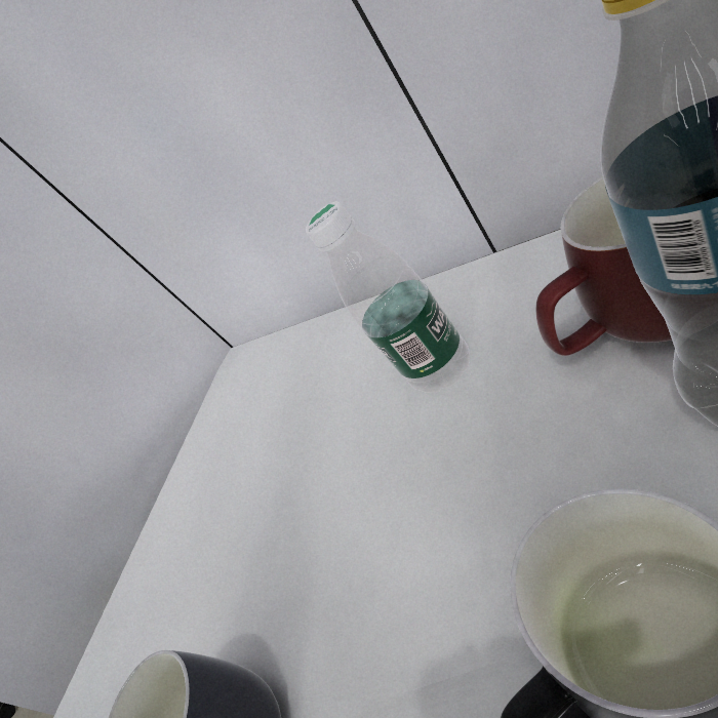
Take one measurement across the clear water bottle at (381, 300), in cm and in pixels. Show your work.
Physical span ~ 5.7 cm
Endpoints: (355, 321), (416, 273)
Span in pixels = sqrt((416 - 355)**2 + (321 - 273)**2) = 78 px
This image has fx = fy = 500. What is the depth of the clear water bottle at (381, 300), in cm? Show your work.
Depth = focal length * physical span / span in pixels = 500 * 5.7 / 78 = 36.5 cm
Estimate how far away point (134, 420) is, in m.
0.651
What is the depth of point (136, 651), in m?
0.480
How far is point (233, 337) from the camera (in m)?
0.737
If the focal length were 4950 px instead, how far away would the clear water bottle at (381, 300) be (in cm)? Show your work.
Depth = focal length * physical span / span in pixels = 4950 * 5.7 / 78 = 361.7 cm
